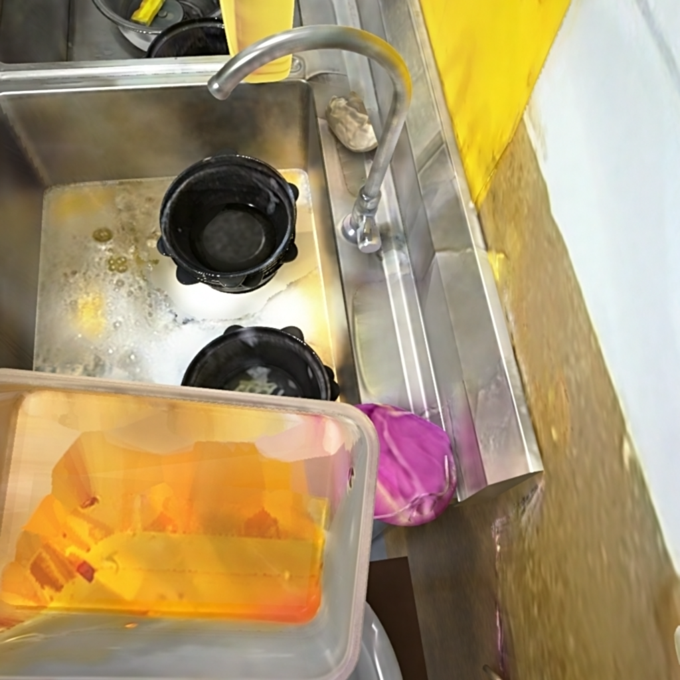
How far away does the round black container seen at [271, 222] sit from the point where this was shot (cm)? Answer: About 95.8 centimetres.
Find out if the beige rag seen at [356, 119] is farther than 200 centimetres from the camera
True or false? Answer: False.
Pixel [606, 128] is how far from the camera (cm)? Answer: About 37.1 centimetres.
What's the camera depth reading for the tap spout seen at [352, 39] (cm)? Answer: About 46.0 centimetres.
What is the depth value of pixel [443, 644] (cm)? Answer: About 90.4 centimetres.
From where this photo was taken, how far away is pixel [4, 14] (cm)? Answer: About 85.8 centimetres.
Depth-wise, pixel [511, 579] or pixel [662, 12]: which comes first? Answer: Pixel [662, 12].
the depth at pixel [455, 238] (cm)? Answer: About 60.8 centimetres.
